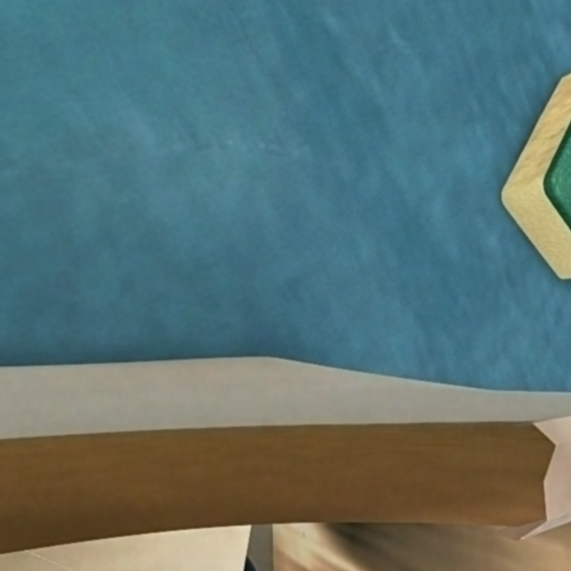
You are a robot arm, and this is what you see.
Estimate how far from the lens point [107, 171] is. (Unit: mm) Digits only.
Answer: 164
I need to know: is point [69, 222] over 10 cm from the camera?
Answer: yes
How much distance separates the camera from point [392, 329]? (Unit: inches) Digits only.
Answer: 8.4
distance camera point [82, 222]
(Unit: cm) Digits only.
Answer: 15.8
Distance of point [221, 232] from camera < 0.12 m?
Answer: no
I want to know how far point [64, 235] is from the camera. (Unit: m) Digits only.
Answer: 0.155
